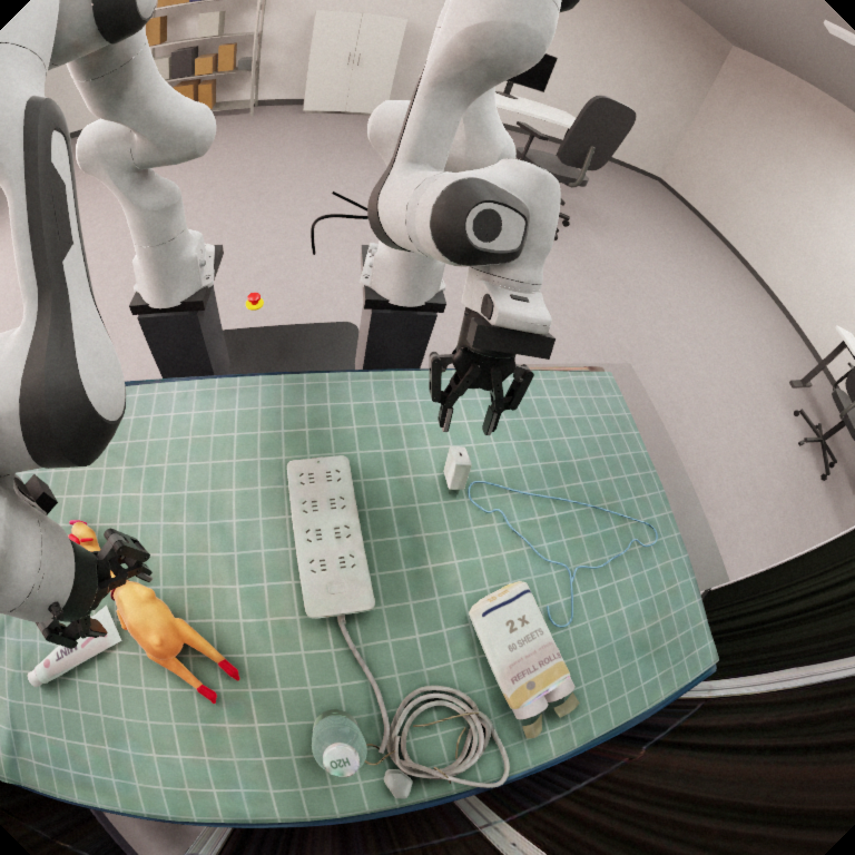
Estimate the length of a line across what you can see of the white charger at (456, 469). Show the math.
Actual size ≈ 6.5 cm
Endpoints: (452, 489), (462, 447)
Apparent size = √((462 - 452)² + (489 - 447)²) = 43 px
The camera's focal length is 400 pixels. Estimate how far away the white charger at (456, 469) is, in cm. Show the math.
Distance = focal length × actual size / apparent size = 400 × 6.5 / 43 = 60.5 cm
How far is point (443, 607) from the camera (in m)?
0.519
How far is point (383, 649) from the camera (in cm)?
47.1
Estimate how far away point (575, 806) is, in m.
0.458
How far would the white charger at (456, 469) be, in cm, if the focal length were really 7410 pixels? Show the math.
Distance = focal length × actual size / apparent size = 7410 × 6.5 / 43 = 1120.1 cm
